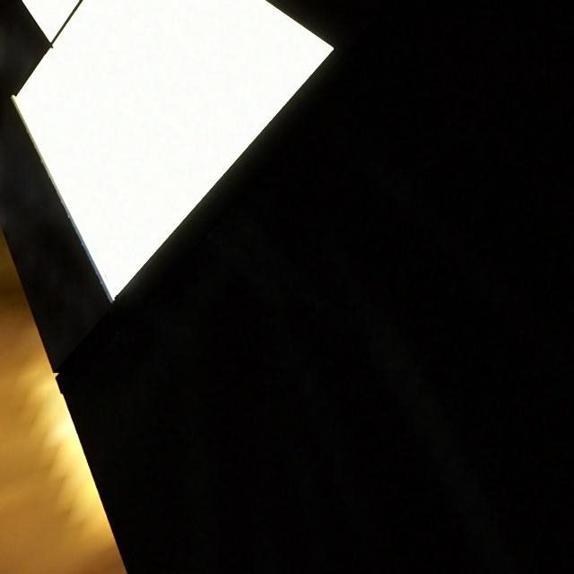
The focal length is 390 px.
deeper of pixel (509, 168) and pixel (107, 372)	Pixel (107, 372).
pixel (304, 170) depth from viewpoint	5.0 feet.
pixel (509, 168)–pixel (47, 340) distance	7.2 feet.
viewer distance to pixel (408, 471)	3.8 feet.
